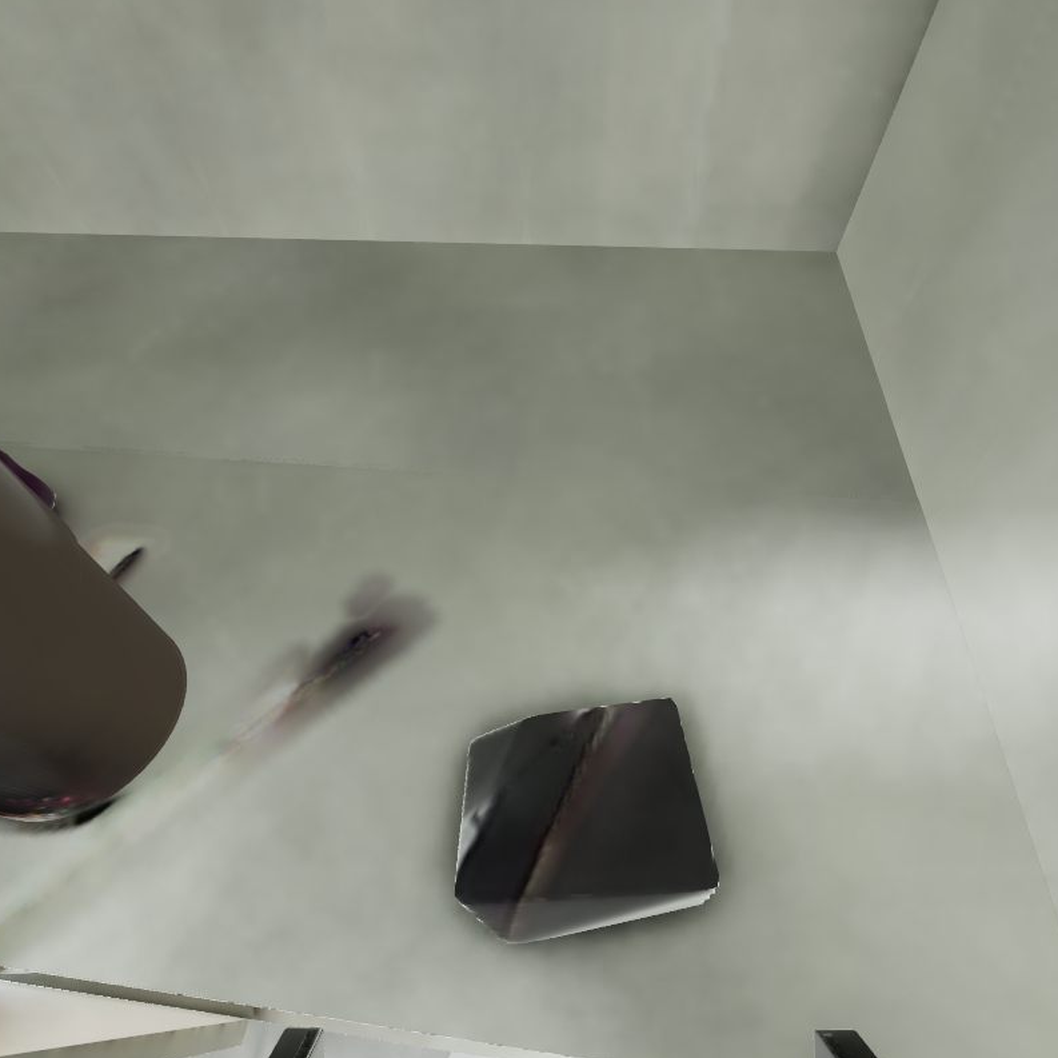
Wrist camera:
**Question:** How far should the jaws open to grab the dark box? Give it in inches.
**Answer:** I'd estimate 3.0 in.

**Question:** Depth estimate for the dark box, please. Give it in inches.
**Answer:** I'd estimate 7.2 in.

